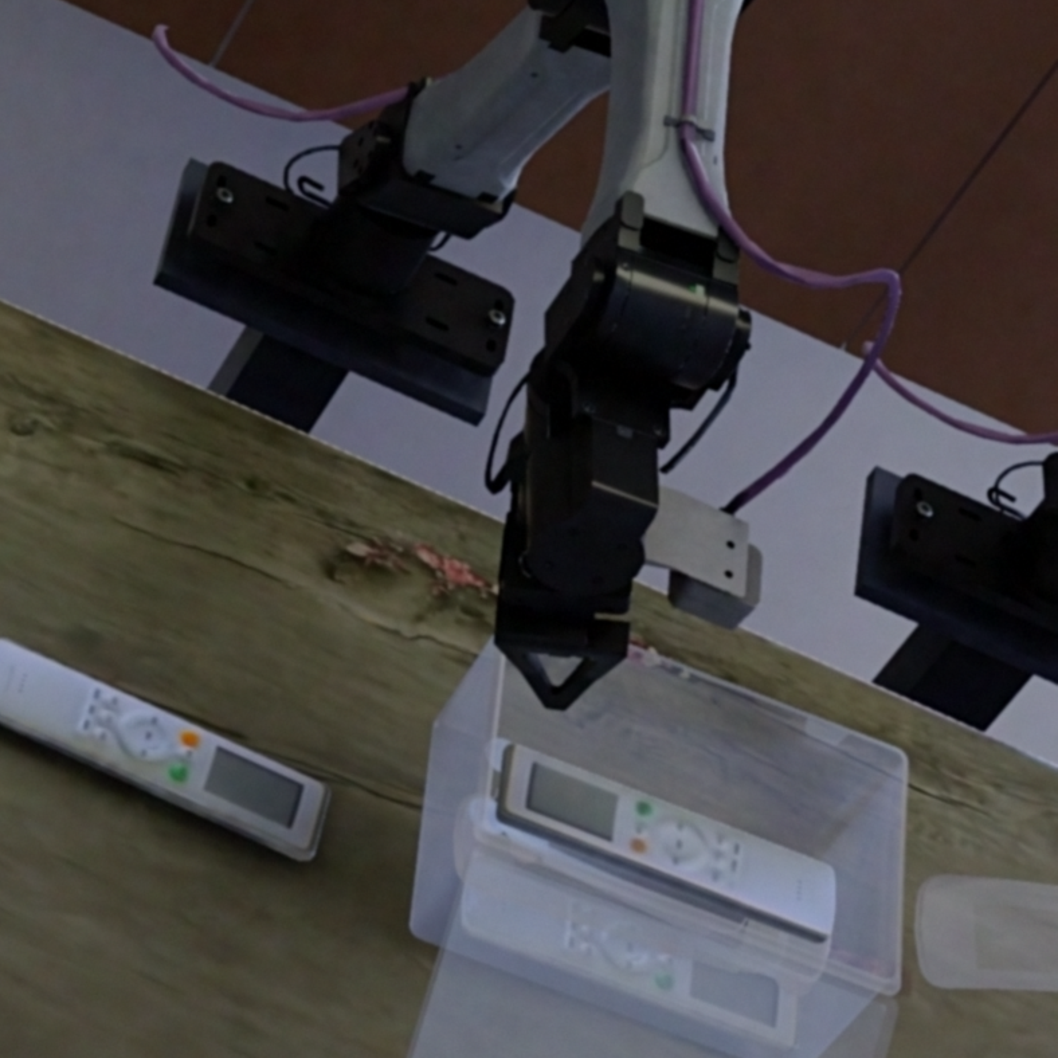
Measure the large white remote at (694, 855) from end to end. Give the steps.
True size ≈ 20.0 cm
Endpoints: (499, 780), (834, 909)
Size in the image = √((834 − 499)² + (909 − 780)²) = 359 px
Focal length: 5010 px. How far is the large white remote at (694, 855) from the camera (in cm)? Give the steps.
Distance = focal length × true size / size in the image = 5010 × 20.0 / 359 = 279.1 cm
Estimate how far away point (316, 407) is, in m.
2.979
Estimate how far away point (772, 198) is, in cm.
421.2
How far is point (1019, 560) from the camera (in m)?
2.964
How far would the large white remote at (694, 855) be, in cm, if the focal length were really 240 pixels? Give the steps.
Distance = focal length × true size / size in the image = 240 × 20.0 / 359 = 13.4 cm
